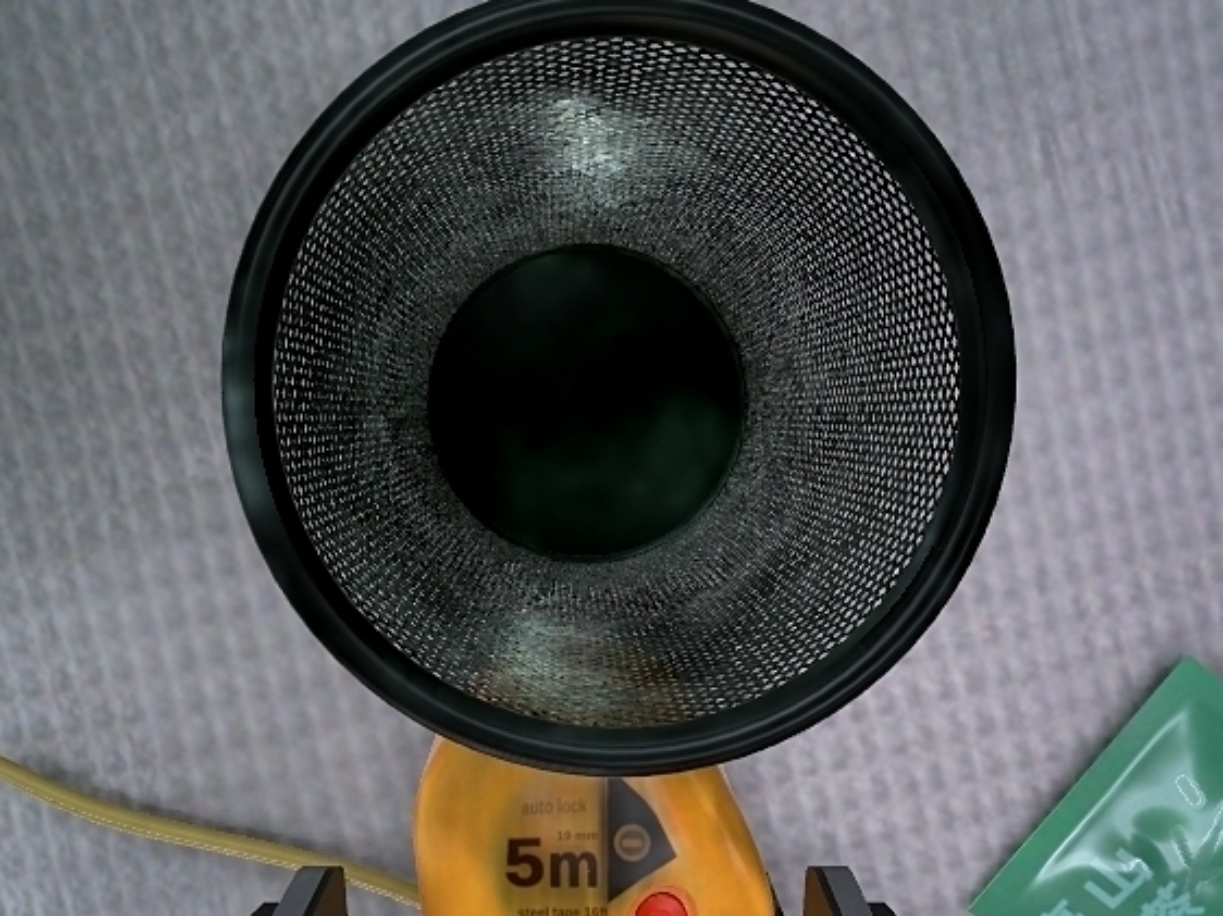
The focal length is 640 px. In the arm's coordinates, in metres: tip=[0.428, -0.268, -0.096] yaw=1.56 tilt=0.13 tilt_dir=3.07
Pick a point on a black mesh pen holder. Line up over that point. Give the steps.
Black mesh pen holder: pixel (612, 353)
Where the gripper would land: (576, 868)
Gap right in the picture ≈ 0.009 m
Gap up in the picture ≈ 0.106 m
Picture right, in the arm's axes = (cos(yaw), sin(yaw)) = (cos(1.56), sin(1.56)) = (0.011, 1.000)
Picture up, in the arm's axes = (-sin(yaw), cos(yaw)) = (-1.000, 0.011)
Move = gap right · picture right + gap up · picture up = 0.009 · (0.011, 1.000) + 0.106 · (-1.000, 0.011) = (-0.106, 0.010) m
Goal = tip + move = (0.428, -0.268) + (-0.106, 0.010) = (0.322, -0.258) m
Distance to move = √((-0.106)² + 0.010²) = 0.106 m
Lined up already (within 0.02 m)? 0.106 ≥ 0.02, so no
